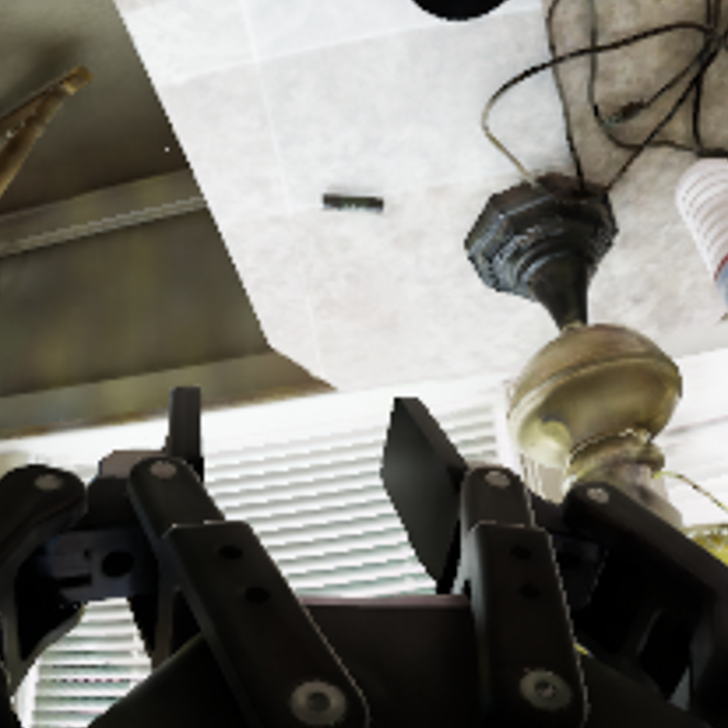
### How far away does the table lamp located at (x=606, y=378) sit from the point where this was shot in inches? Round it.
19 in.

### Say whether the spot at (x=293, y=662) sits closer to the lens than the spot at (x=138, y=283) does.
Yes.

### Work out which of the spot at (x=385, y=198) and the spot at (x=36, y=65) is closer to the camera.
The spot at (x=385, y=198).

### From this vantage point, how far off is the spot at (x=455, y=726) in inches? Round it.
3 in.

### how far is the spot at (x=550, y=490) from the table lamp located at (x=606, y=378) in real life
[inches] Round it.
14 in.

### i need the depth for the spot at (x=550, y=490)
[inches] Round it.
32 in.

